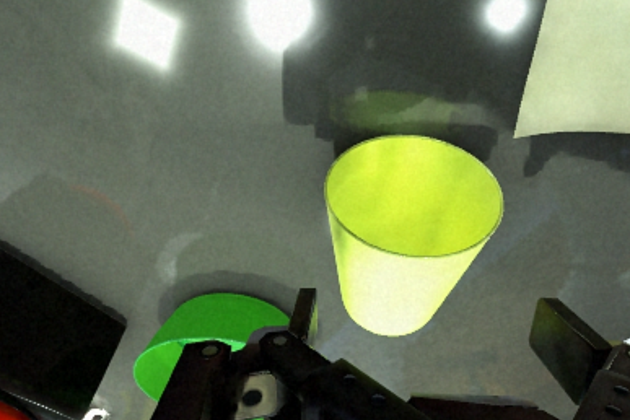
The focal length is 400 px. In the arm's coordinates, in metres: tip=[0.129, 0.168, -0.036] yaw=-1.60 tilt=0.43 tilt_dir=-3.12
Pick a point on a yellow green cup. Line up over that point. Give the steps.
Yellow green cup: pixel (386, 199)
Where the gripper would land: (418, 291)
Offset right in the image ≈ -0.008 m
Offset up in the image ≈ -0.002 m
Image right, in the arm's axes = (cos(yaw), sin(yaw)) = (cos(-1.60), sin(-1.60)) = (-0.029, -1.000)
Image up, in the arm's axes = (-sin(yaw), cos(yaw)) = (1.000, -0.029)
Move = offset right · image right + offset up · image up = -0.008 · (-0.029, -1.000) + (-0.002) · (1.000, -0.029) = (-0.002, 0.008) m
Goal = tip + move = (0.129, 0.168) + (-0.002, 0.008) = (0.127, 0.176) m
Length of the move = √((-0.002)² + 0.008²) = 0.008 m
Already lined up (within 0.02 m)? 0.008 < 0.02, so yes
